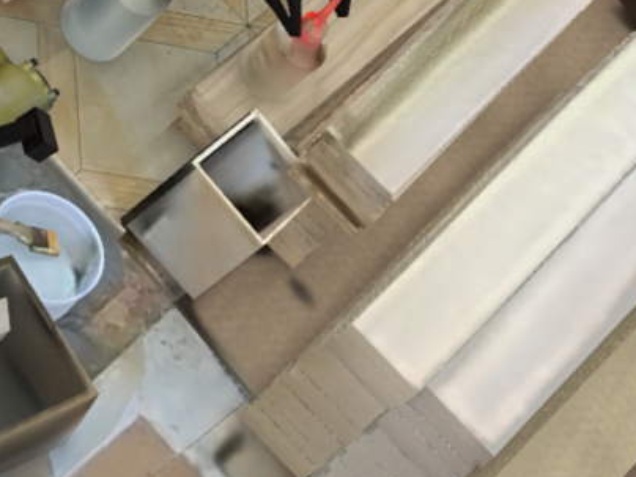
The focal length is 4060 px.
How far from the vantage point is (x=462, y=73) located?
3.97 metres

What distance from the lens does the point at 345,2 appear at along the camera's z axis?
4001mm

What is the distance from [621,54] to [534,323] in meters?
0.36

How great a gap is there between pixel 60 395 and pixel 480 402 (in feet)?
1.30

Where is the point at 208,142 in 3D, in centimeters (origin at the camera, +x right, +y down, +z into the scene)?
(-10.9, -9.6, 406.0)

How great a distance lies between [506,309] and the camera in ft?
12.62

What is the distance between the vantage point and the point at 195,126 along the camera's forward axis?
159.77 inches

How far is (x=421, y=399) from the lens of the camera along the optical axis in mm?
3781

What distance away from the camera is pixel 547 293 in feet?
12.72

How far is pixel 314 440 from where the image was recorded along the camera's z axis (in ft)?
12.84

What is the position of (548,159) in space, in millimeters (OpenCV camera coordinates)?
(225, -77, 3969)

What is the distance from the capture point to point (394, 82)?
3.92 m

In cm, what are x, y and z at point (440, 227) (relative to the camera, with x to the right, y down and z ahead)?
(11.8, -1.1, 392.9)

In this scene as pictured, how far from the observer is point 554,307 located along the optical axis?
12.714 feet
